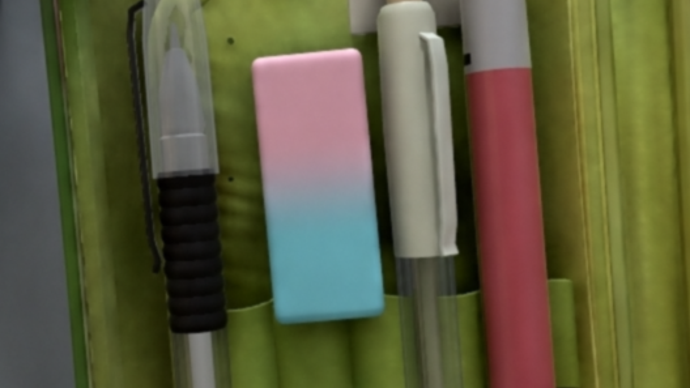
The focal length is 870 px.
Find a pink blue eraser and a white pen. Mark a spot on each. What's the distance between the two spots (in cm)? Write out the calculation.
Pink blue eraser: pixel (298, 188), depth ~ 15.3 cm
White pen: pixel (418, 180), depth ~ 15.2 cm
Offset in the image plane ~ 2.1 cm
Depth offset = 15.3 - 15.2 = 0.1 cm
Straight-line distance = sqrt(offset in the image plane**2 + depth offset**2) = sqrt(2.1**2 + 0.1**2) = 2.1 cm
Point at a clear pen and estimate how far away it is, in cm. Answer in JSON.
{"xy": [170, 51], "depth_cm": 15.3}
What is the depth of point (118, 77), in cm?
17.5
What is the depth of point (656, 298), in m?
0.151
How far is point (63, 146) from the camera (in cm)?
15.7
